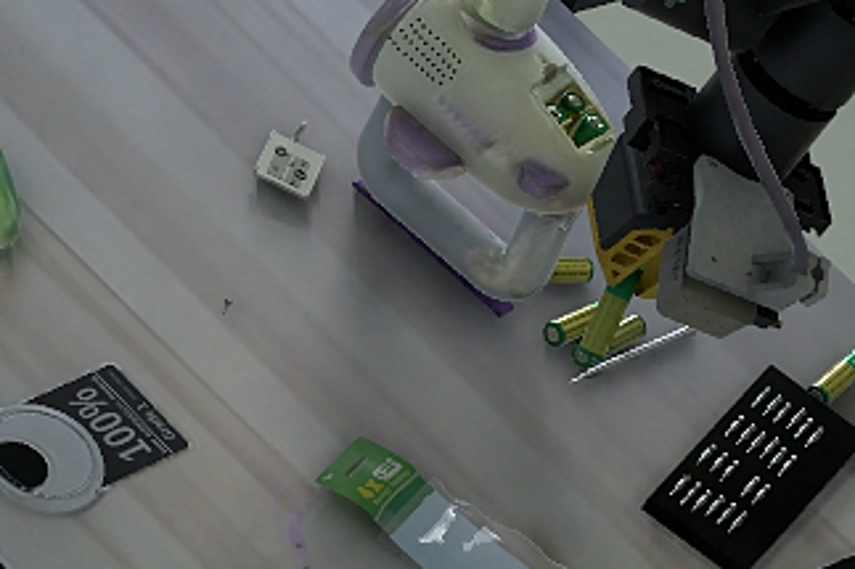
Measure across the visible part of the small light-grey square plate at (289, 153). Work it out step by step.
Real size: about 3.0 cm
Edge pixels: (267, 142), (319, 168)
Size in pixels = sqrt((319 - 267)^2 + (168 - 142)^2) = 58 px
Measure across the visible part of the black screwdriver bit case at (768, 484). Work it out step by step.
Real size: about 6.5 cm
Edge pixels: (709, 431), (801, 514)
Size in pixels = sqrt((801 - 709)^2 + (514 - 431)^2) = 124 px
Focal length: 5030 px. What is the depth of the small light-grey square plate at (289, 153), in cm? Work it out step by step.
Distance from the camera = focal length * real size / size in pixels = 5030 * 3.0 / 58 = 260.2 cm
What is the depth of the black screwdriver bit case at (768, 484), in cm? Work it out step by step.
Distance from the camera = focal length * real size / size in pixels = 5030 * 6.5 / 124 = 263.7 cm
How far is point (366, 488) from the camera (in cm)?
244.0
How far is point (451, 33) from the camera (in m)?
2.512
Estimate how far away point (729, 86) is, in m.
2.219
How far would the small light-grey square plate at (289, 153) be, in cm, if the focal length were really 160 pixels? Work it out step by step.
Distance from the camera = focal length * real size / size in pixels = 160 * 3.0 / 58 = 8.3 cm
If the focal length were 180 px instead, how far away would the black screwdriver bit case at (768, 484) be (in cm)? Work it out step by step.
Distance from the camera = focal length * real size / size in pixels = 180 * 6.5 / 124 = 9.4 cm
